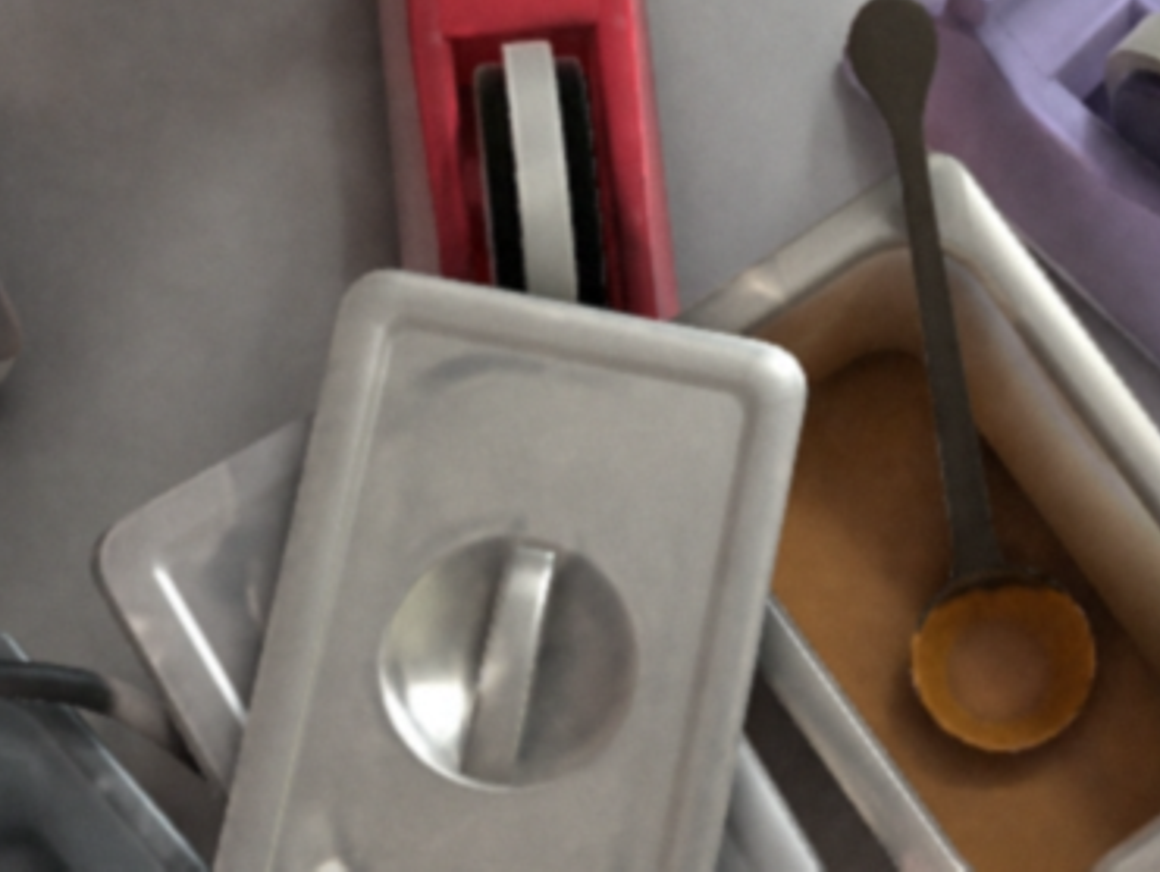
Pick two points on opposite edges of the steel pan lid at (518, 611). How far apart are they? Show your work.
Actual size: about 11.1 cm
Edge pixels: (282, 564), (755, 659)
Size in pixels = sqrt((755 - 282)^2 + (659 - 564)^2) = 482 px
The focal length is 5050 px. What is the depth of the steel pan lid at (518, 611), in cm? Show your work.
Distance from the camera = focal length * actual size / size in pixels = 5050 * 11.1 / 482 = 116.3 cm
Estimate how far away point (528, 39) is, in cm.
127.3
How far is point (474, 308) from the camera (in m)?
1.186
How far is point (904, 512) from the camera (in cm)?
127.3
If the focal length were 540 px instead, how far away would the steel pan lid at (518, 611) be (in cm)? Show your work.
Distance from the camera = focal length * actual size / size in pixels = 540 * 11.1 / 482 = 12.4 cm
